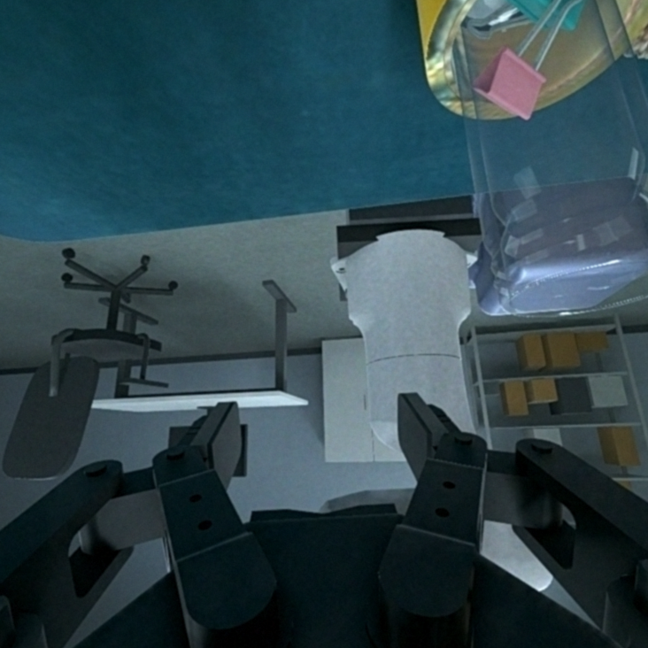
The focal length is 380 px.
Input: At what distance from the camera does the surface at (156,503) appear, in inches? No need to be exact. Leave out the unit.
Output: 4
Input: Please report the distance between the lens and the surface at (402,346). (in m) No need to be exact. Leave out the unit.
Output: 0.41
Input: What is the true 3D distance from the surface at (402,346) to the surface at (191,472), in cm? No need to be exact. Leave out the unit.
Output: 34
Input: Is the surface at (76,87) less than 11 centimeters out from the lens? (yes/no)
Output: no
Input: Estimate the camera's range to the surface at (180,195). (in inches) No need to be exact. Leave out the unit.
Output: 15
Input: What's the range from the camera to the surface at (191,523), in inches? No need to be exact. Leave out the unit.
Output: 3
